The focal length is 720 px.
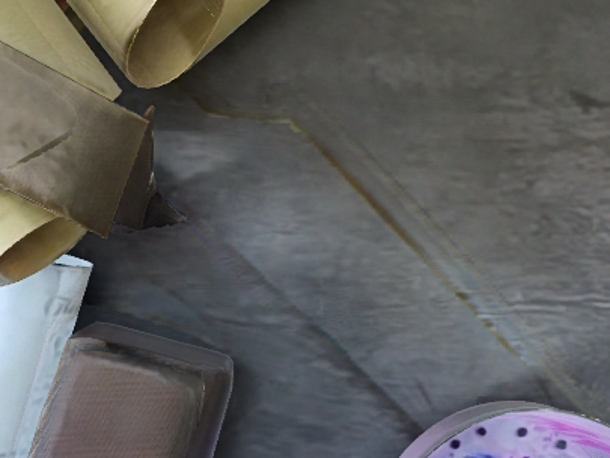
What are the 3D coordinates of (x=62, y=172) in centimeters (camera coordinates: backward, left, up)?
(-15.8, 5.0, 1.1)

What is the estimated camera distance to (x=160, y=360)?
0.196 meters

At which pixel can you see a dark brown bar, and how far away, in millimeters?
[173,396], 193 millimeters

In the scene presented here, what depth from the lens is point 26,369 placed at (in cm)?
20.0

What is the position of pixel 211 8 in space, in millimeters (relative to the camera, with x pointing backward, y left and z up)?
(-189, 23, 55)

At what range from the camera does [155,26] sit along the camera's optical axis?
0.195 m

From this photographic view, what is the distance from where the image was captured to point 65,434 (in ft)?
0.626

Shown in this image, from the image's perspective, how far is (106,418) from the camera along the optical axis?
0.192 metres

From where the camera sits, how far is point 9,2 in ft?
0.532

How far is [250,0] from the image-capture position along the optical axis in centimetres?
21.4

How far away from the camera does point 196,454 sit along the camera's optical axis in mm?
199
